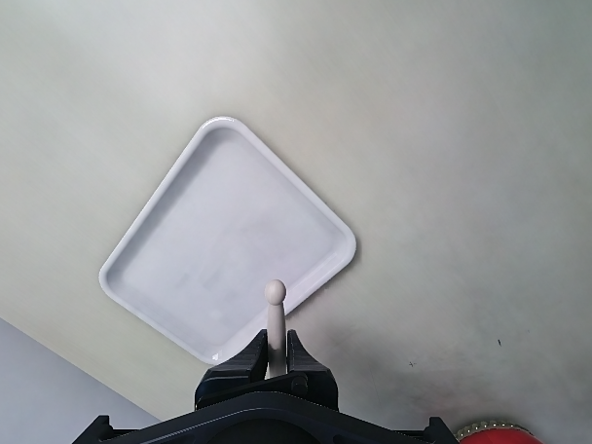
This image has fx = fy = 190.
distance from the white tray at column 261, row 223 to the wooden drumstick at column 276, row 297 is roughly 9.5 centimeters
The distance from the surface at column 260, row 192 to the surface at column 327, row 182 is 6.9 centimeters.
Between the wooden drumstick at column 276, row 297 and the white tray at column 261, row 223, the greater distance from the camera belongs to the white tray.
